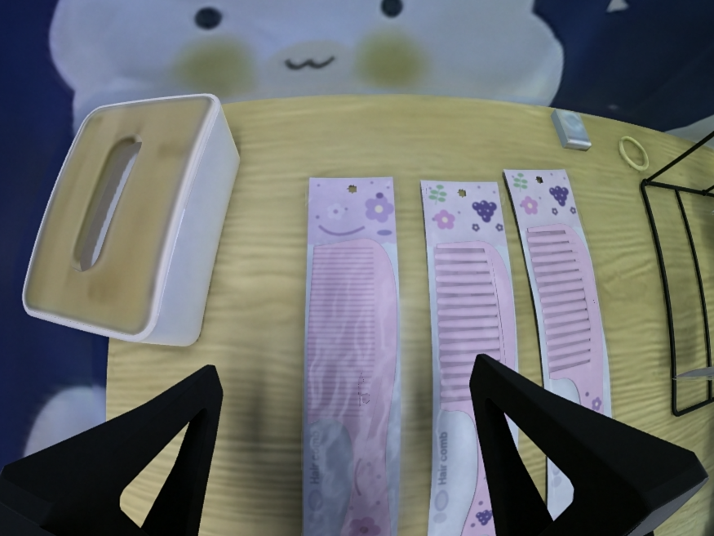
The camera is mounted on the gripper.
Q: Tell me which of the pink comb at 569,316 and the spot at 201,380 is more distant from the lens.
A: pink comb at 569,316
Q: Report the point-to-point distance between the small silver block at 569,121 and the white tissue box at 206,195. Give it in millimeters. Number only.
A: 295
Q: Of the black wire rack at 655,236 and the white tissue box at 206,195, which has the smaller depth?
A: white tissue box
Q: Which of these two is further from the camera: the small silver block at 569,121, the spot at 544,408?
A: small silver block at 569,121
